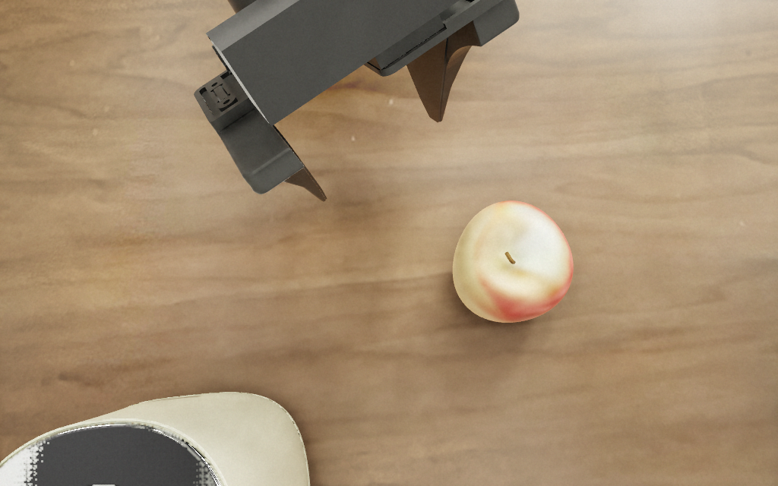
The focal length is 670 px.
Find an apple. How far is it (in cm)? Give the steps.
Position in the image: (532, 258)
Edge pixels: (513, 200), (513, 322)
Apparent size = 322 - 200 = 122 px
Actual size ~ 6.6 cm
Depth = focal length * actual size / apparent size = 670 * 6.6 / 122 = 36.2 cm
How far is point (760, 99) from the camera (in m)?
0.420
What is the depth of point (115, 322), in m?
0.414
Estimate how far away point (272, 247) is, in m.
0.418
